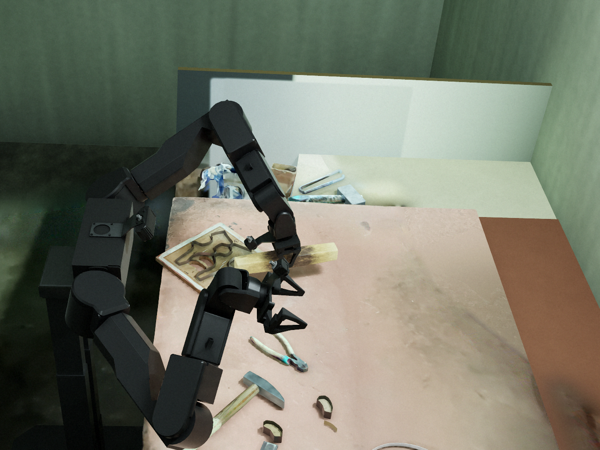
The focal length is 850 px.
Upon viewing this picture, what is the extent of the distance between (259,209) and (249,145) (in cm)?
17.1

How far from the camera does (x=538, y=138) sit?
9.726 ft

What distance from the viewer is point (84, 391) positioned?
232.4 cm

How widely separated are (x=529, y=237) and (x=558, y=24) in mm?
731

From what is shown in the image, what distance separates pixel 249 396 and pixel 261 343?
184 millimetres

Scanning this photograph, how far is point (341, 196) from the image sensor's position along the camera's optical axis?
9.014ft

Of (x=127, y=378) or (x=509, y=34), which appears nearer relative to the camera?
(x=127, y=378)

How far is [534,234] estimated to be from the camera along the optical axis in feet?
8.85

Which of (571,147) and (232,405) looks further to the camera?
(571,147)

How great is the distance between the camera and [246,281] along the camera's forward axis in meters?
1.81

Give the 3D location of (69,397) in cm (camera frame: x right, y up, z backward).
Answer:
(-63.4, -47.3, -233.7)

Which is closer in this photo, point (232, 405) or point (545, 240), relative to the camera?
point (232, 405)

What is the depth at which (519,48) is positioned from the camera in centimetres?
318.9

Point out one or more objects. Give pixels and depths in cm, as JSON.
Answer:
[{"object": "metal handle", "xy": [327, 175], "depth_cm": 286.4}, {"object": "hammer", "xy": [258, 382], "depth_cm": 203.0}, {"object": "pliers", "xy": [287, 360], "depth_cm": 211.0}]

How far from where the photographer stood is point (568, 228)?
2.68 metres

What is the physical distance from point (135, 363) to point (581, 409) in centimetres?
112.4

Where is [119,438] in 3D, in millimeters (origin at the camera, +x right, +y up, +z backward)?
(-627, -743, -2958)

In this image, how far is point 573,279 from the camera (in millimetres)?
2538
